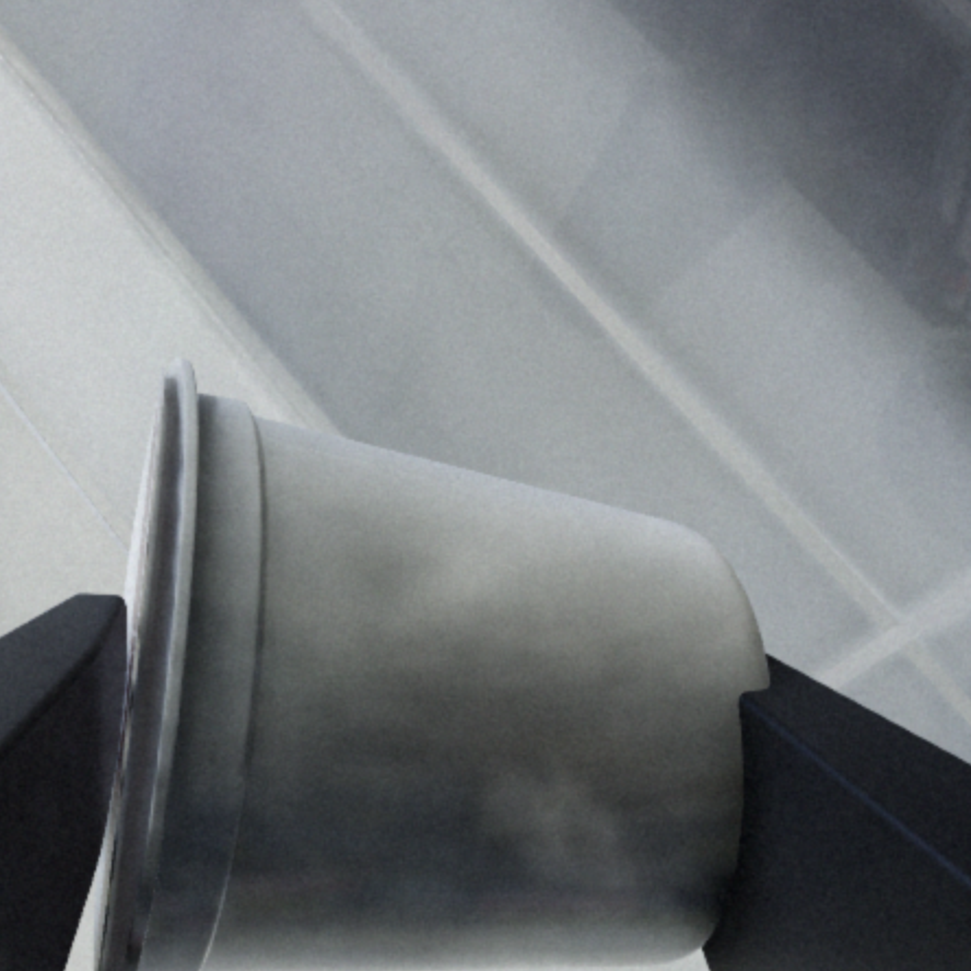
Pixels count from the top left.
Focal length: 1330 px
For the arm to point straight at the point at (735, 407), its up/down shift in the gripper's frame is 0.049 metres down.
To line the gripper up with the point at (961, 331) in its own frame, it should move 0.132 metres to the right and 0.020 metres down.
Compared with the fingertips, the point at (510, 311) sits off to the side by 0.046 metres to the right.
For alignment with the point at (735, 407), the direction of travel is right.
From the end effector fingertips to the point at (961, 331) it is 0.224 metres.
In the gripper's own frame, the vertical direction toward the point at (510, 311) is down.
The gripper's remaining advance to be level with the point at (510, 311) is 0.257 metres.
